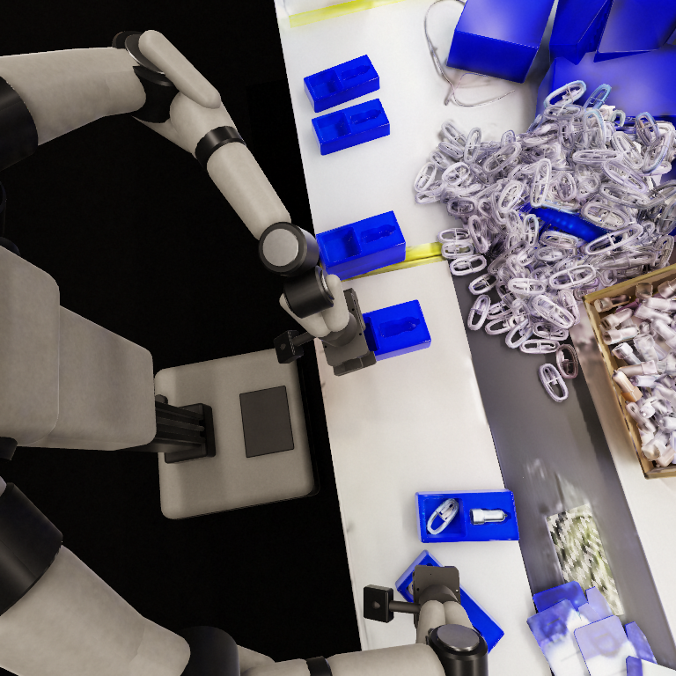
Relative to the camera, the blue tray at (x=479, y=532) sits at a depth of 0.73 m.
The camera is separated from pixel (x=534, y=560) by 0.74 m.
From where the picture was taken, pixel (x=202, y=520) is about 1.49 m away.
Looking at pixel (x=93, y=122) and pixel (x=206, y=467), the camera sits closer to pixel (x=206, y=467).
